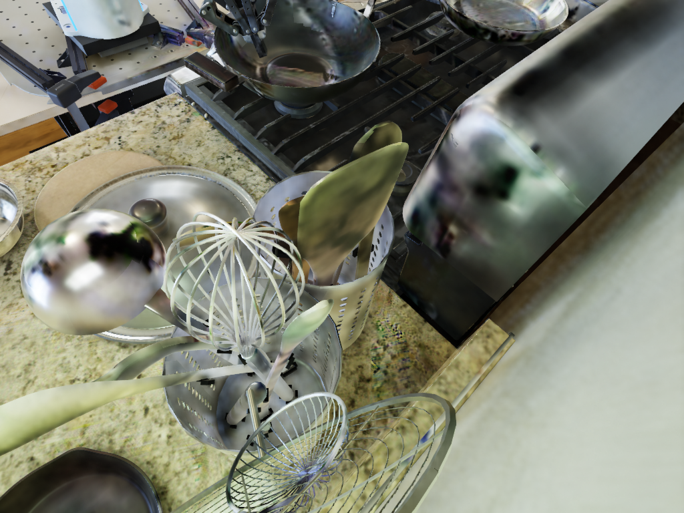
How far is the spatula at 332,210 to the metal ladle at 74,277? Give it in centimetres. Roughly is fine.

Roughly 15 centimetres

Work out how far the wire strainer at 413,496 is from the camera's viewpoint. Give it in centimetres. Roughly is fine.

Roughly 9 centimetres

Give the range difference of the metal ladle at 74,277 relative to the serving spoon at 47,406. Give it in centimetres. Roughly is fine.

Roughly 6 centimetres

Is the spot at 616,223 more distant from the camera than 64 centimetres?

Nope

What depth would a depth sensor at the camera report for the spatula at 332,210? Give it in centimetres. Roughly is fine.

Roughly 22 centimetres

